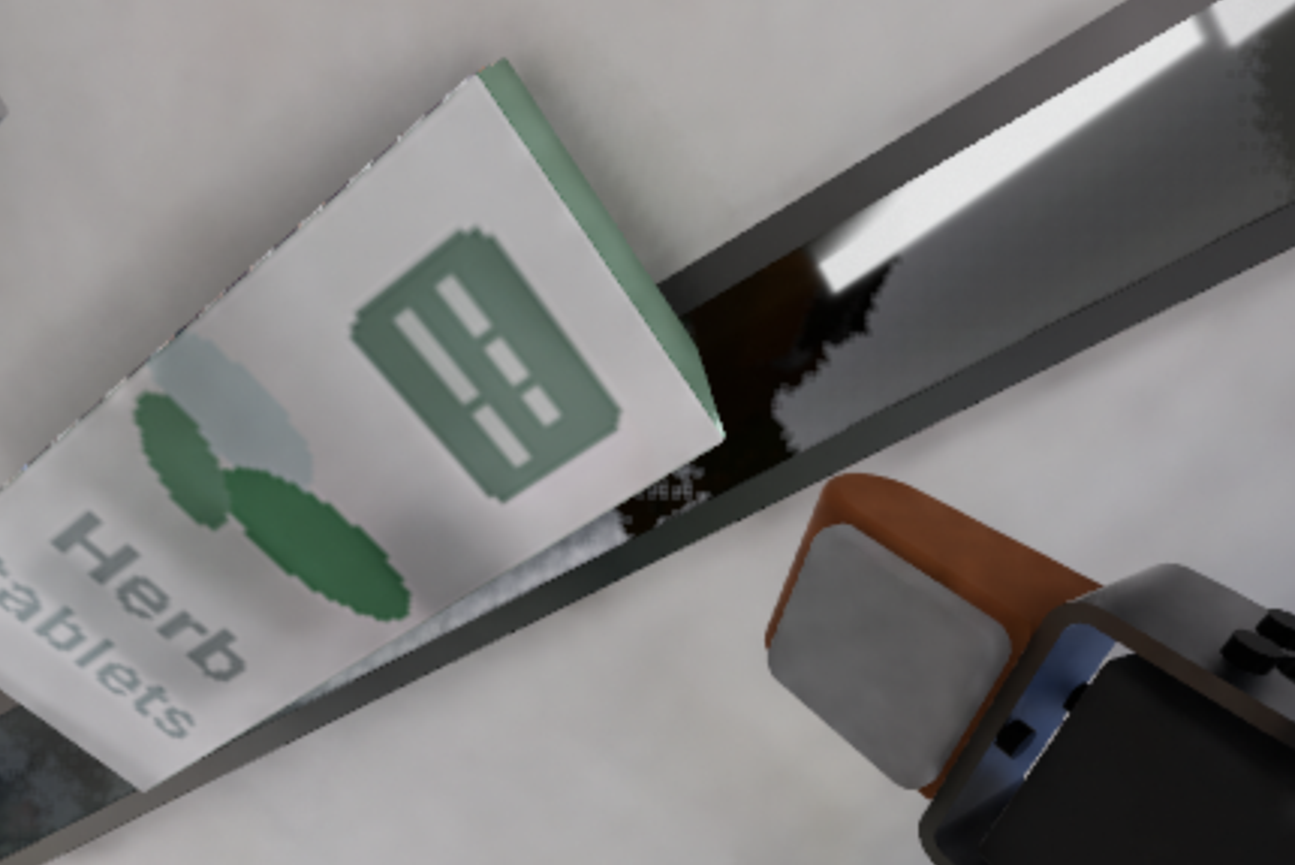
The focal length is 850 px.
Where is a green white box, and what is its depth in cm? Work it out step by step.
Pixel: (435, 444)
Opposite edges: (188, 322), (396, 638)
Size in pixels = sqrt((396 - 188)**2 + (638 - 322)**2) = 378 px
True size ~ 5.7 cm
Distance = focal length * true size / size in pixels = 850 * 5.7 / 378 = 12.8 cm
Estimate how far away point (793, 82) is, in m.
0.129
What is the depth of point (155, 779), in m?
0.161
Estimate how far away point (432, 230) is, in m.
0.106
